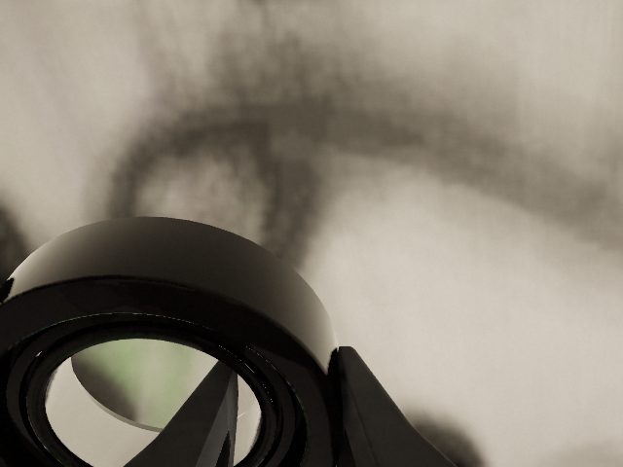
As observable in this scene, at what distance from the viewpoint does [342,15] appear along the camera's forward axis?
0.357 ft

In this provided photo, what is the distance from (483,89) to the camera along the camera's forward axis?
0.386ft

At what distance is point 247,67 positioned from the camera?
0.373ft

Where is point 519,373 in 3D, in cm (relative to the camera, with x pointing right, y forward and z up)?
(6.4, 16.3, -4.3)

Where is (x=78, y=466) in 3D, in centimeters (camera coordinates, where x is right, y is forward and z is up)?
(-4.7, 10.7, -4.7)

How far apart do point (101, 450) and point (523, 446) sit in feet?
0.452

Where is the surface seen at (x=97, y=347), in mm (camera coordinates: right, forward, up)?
(-62, 152, -33)

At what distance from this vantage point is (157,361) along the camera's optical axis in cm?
15.6

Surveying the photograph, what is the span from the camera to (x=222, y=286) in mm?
84

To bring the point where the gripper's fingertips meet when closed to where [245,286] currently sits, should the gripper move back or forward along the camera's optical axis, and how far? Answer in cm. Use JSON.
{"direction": "back", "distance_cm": 2.6}

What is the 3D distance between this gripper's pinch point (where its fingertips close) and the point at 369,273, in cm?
4.0

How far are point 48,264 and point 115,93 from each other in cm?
4.5

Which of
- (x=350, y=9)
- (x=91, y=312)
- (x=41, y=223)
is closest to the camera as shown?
(x=91, y=312)

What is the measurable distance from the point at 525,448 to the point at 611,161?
0.346ft

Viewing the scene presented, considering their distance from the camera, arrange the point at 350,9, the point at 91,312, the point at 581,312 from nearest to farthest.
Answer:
the point at 91,312, the point at 350,9, the point at 581,312

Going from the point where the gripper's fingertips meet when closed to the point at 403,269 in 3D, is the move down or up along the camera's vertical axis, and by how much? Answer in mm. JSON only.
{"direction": "up", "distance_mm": 20}

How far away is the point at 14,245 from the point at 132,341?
41 mm

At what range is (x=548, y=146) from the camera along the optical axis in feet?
0.410

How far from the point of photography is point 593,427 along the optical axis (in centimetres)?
17.7

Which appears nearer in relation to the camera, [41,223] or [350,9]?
[350,9]

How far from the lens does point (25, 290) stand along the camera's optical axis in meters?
0.082

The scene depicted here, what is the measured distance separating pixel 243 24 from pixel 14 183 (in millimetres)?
67

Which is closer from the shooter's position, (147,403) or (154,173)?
(154,173)

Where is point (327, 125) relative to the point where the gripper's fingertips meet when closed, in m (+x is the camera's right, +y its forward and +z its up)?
(0.009, 0.007, 0.055)

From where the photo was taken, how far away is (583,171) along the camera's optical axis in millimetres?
129

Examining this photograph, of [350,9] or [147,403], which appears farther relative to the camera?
[147,403]

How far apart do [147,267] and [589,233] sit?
0.113 meters
